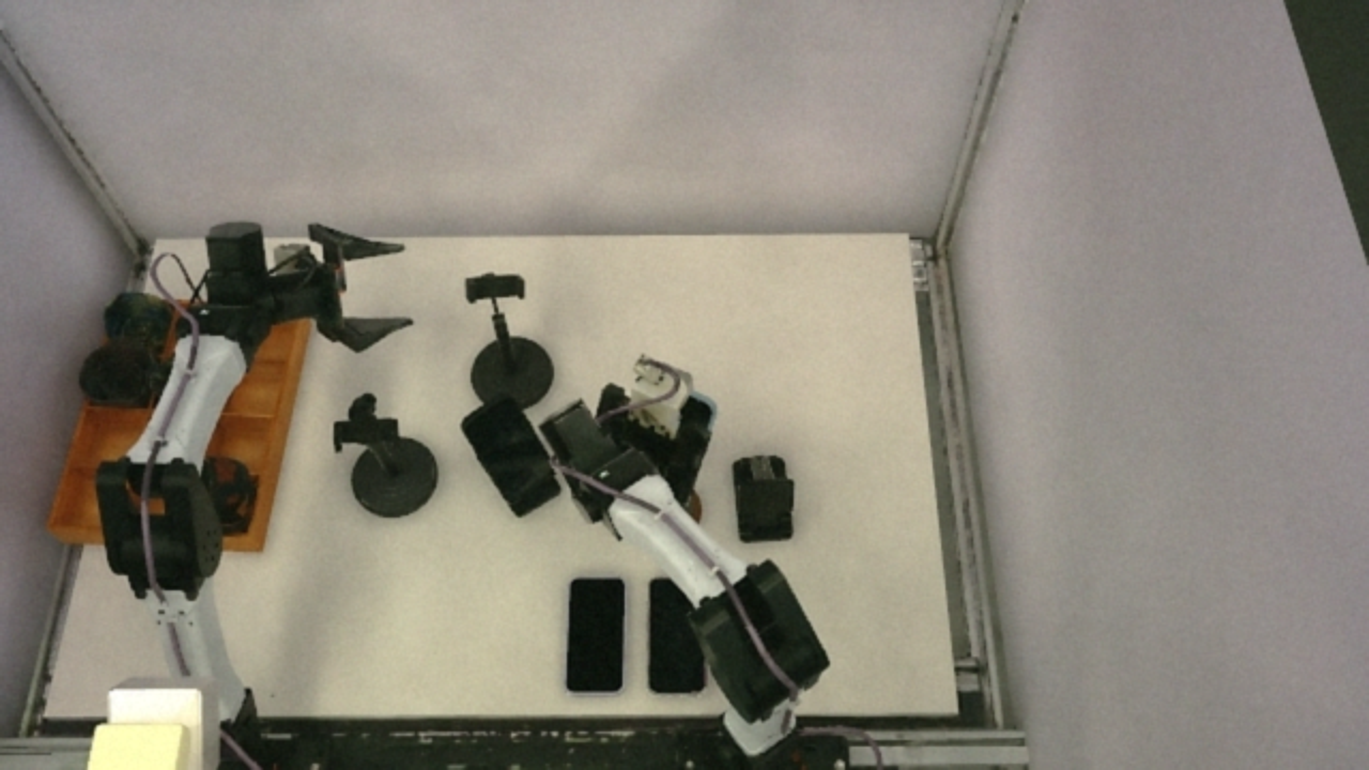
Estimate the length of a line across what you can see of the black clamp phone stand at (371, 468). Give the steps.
True span ≈ 9.6 cm
Opposite edges: (352, 488), (405, 436)
Apparent span = √((405 - 352)² + (488 - 436)²) = 74 px
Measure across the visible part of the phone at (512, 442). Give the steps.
True span ≈ 7.3 cm
Opposite edges: (483, 462), (532, 430)
Apparent span = √((532 - 483)² + (462 - 430)²) = 59 px
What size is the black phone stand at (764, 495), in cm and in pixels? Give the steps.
True span ≈ 11.0 cm
Opposite edges: (761, 456), (768, 540)
Apparent span = √((768 - 761)² + (540 - 456)²) = 84 px
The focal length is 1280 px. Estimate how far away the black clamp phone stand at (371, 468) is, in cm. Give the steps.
Distance = focal length × true span / apparent span = 1280 × 9.6 / 74 = 166.1 cm
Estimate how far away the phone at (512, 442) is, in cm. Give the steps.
Distance = focal length × true span / apparent span = 1280 × 7.3 / 59 = 158.4 cm
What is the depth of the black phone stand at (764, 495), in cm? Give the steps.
Distance = focal length × true span / apparent span = 1280 × 11.0 / 84 = 167.6 cm
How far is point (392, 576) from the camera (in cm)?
162.9
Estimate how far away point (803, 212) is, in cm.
188.3
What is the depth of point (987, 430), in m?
1.699
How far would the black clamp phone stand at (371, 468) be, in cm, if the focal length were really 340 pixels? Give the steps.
Distance = focal length × true span / apparent span = 340 × 9.6 / 74 = 44.1 cm
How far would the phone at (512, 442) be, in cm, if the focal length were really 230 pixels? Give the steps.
Distance = focal length × true span / apparent span = 230 × 7.3 / 59 = 28.5 cm
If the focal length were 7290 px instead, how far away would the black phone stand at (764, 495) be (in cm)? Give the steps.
Distance = focal length × true span / apparent span = 7290 × 11.0 / 84 = 954.6 cm
